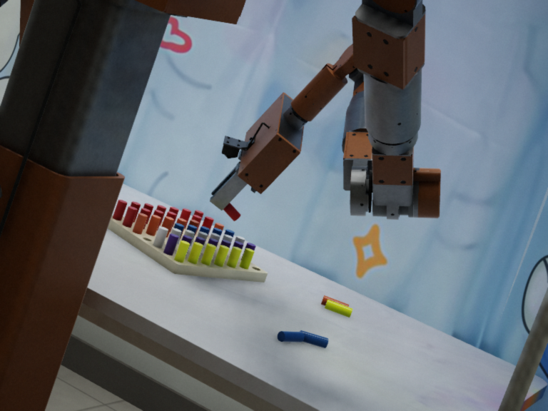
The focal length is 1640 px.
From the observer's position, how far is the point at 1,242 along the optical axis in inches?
76.86

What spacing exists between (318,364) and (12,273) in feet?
1.455

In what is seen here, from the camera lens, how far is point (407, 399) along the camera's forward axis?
2.147 meters

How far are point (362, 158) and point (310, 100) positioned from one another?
0.850ft

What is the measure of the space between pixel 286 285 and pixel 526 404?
0.404m

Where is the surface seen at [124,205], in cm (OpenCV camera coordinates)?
(-22.3, -0.1, 245.0)

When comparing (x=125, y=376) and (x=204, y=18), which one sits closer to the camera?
(x=204, y=18)

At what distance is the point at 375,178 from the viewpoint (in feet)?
6.526

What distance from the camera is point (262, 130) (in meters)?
2.368

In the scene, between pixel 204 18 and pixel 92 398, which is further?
pixel 92 398

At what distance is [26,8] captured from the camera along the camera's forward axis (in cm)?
237.3

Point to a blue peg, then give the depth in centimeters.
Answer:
[309, 337], 223.0 centimeters

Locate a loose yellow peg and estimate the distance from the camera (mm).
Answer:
(347,312), 2440 mm

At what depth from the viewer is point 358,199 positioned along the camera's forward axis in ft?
6.678

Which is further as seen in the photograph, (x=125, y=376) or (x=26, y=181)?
(x=125, y=376)

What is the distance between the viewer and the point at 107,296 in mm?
2119

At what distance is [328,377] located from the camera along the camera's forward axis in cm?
211.8

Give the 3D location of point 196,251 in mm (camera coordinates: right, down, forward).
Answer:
(-112, 66, 2361)

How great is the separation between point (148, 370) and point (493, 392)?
1743 mm
